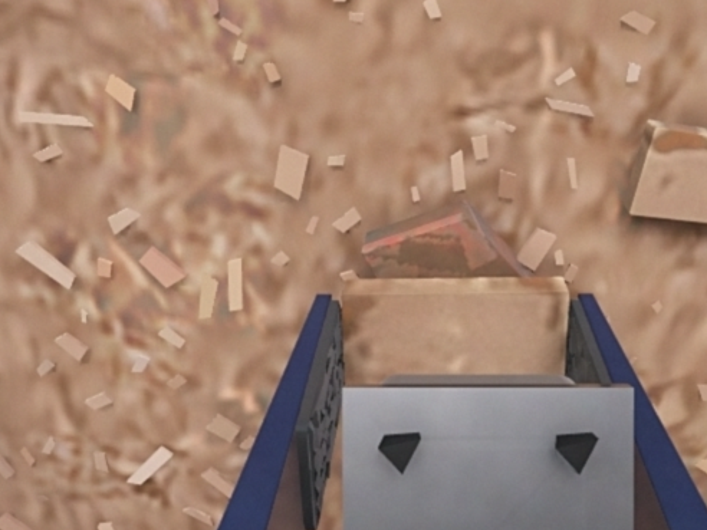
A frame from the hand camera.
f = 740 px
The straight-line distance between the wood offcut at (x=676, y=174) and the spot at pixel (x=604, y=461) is 13.5cm.
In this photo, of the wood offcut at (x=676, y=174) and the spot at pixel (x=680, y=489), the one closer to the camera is the spot at pixel (x=680, y=489).
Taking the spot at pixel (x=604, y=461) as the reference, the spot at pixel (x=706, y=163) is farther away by 11.2cm.
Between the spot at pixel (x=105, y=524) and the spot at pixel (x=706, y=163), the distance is 22.1cm.
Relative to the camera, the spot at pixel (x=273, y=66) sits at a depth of 18.8cm.
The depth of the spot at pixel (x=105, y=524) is 25.9cm.
